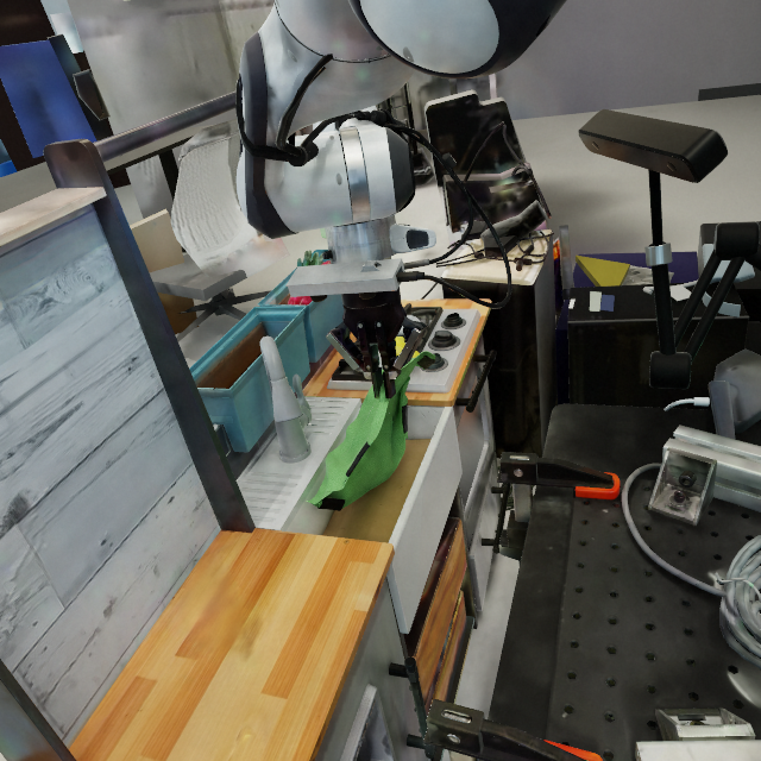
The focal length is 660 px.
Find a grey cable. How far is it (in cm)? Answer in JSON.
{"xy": [628, 515], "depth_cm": 56.1}
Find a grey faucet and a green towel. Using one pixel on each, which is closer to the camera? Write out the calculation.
Grey faucet: at (282, 392), depth ≈ 85.7 cm
Green towel: at (369, 469), depth ≈ 103.0 cm
Depths: 85.7 < 103.0
Closer to the camera: grey faucet
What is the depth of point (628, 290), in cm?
160.4
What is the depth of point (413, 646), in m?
1.106
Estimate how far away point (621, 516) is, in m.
0.571
